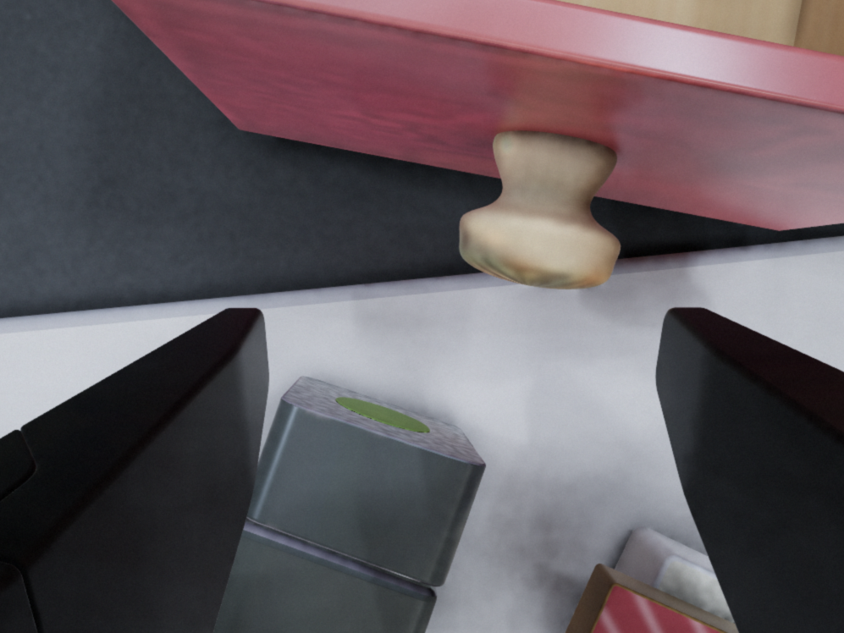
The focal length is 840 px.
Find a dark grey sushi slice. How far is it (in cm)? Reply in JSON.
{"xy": [401, 514], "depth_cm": 13.6}
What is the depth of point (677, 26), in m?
0.082
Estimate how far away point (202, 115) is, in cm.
17.9
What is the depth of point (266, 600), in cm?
13.4
